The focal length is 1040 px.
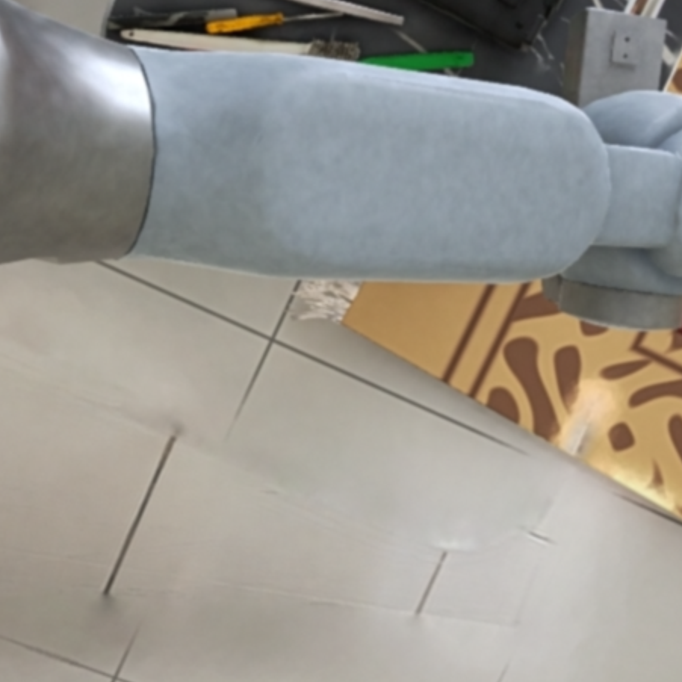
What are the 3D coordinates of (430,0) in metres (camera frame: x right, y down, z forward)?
(0.066, -0.250, 0.769)

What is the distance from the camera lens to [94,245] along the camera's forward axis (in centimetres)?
32.5

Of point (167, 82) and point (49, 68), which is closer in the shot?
point (49, 68)

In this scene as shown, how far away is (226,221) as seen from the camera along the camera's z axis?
13.03 inches

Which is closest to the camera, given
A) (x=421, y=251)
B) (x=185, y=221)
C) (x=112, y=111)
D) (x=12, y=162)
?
(x=12, y=162)

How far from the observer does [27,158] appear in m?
0.282

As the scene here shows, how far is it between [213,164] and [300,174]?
2.7 centimetres

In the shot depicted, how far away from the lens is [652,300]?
45.6 centimetres

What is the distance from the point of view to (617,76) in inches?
20.49

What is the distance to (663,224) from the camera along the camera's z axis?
1.397 feet

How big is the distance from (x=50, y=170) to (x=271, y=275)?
8.5cm

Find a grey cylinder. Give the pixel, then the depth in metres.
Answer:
(203,15), 0.749 metres

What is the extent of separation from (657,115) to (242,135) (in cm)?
20.2

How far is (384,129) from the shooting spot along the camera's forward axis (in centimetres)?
34.4

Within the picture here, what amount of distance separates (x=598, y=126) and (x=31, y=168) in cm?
25.8

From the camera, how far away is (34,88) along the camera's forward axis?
28.2 centimetres

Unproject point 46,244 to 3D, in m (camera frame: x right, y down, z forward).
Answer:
(-0.087, -0.029, 0.311)

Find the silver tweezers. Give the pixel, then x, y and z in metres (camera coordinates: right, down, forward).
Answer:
(365, 14), at (0.018, -0.239, 0.768)

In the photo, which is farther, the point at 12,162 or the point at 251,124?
the point at 251,124
